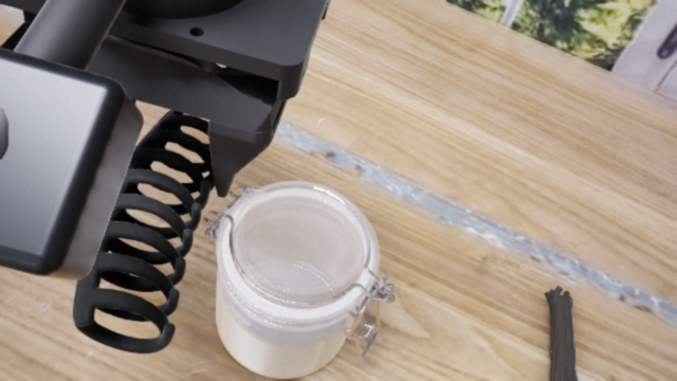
Question: What depth would a depth sensor at the camera report for the clear jar at x=274, y=304? (in cm) Return JSON.
Answer: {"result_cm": 25.2}

Question: depth of point x=218, y=78 relative to point x=89, y=247, how much more
(in cm) Return JSON.
Answer: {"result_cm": 4.9}

Question: Less than 73 cm between the lens and point x=554, y=170? Return JSON.
Answer: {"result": true}

Question: please estimate depth for point x=455, y=310
(in cm) Return JSON.
Answer: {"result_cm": 36.1}

